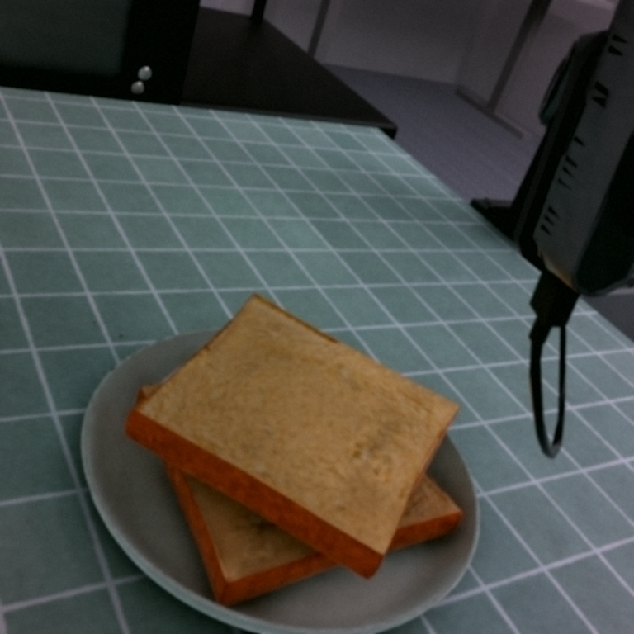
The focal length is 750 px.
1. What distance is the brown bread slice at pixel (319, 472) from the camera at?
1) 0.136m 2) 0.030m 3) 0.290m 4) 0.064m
3
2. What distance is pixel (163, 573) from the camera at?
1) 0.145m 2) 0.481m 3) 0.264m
3
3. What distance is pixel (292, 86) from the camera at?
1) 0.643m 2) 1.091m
2
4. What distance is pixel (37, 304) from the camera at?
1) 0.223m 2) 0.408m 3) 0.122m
2
